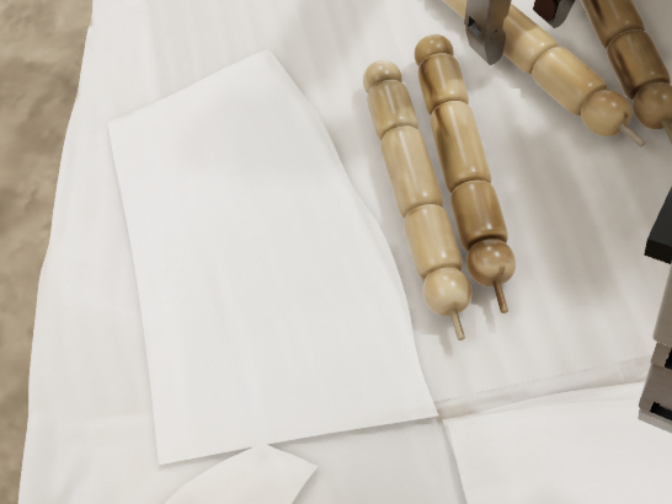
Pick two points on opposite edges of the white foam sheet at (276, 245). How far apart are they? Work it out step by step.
Real span ≈ 27.7 cm
Edges: (135, 270), (380, 227)
Span in pixels = sqrt((380 - 135)^2 + (270 - 227)^2) = 249 px
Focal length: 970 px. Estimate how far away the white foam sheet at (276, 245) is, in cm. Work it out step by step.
Distance from the camera = focal length * real span / span in pixels = 970 * 27.7 / 249 = 107.9 cm
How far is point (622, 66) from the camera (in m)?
1.047
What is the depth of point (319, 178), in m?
1.102
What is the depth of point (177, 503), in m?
0.957
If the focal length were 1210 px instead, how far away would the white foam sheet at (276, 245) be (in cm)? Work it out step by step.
Distance from the camera = focal length * real span / span in pixels = 1210 * 27.7 / 249 = 134.6 cm
